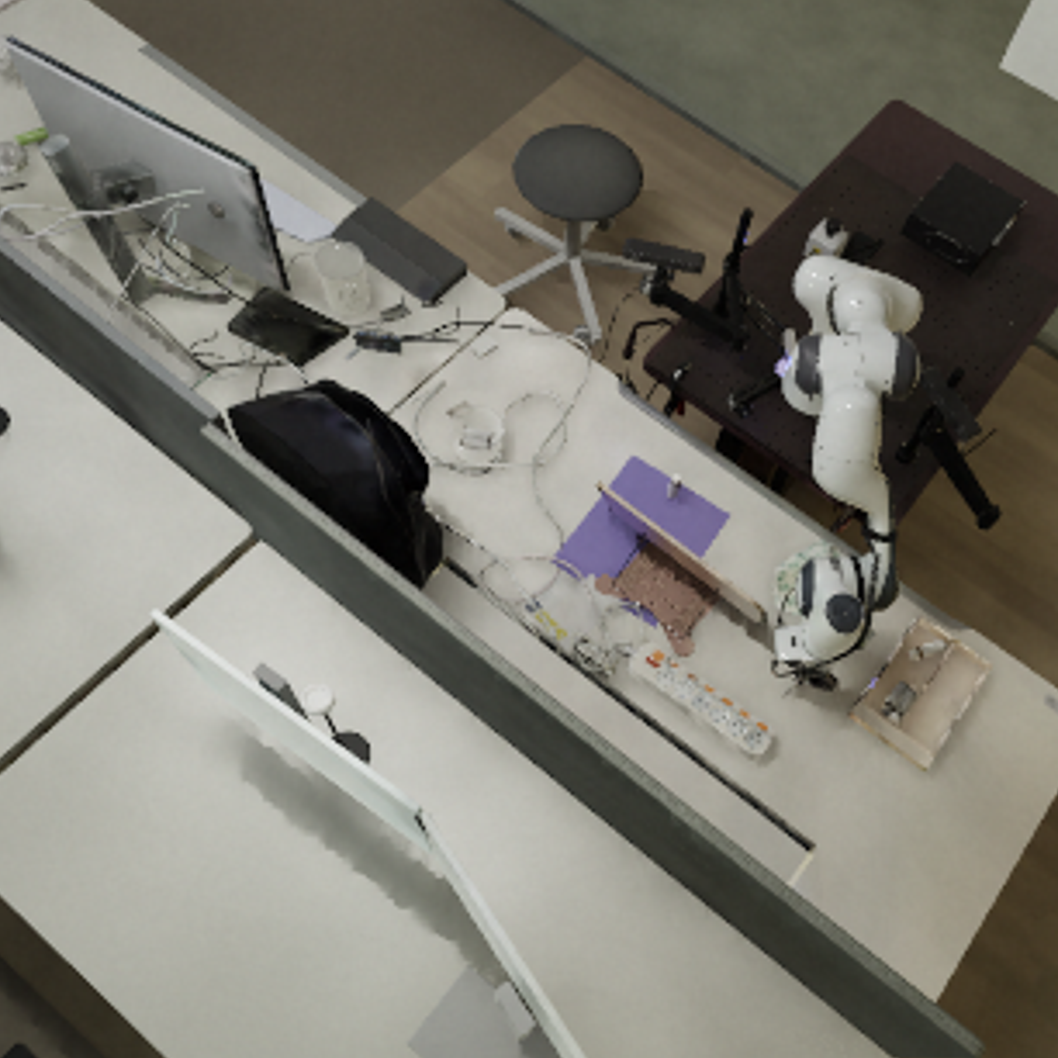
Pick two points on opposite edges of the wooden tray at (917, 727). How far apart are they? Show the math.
True size ≈ 18.8 cm
Edges: (882, 664), (959, 718)
Size in the image = √((959 - 882)² + (718 - 664)²) = 94 px
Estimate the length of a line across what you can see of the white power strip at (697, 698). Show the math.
True size ≈ 33.9 cm
Edges: (626, 648), (767, 748)
Size in the image = √((767 - 626)² + (748 - 648)²) = 173 px
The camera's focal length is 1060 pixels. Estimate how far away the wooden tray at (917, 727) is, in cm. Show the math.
Distance = focal length · true size / size in the image = 1060 · 18.8 / 94 = 212.0 cm
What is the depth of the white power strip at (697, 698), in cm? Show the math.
Distance = focal length · true size / size in the image = 1060 · 33.9 / 173 = 207.7 cm
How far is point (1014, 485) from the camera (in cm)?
330.9
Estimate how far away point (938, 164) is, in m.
2.85
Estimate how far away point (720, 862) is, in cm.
166.2
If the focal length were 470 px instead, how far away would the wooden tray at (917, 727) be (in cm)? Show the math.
Distance = focal length · true size / size in the image = 470 · 18.8 / 94 = 94.0 cm
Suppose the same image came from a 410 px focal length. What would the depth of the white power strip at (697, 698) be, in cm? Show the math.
Distance = focal length · true size / size in the image = 410 · 33.9 / 173 = 80.3 cm
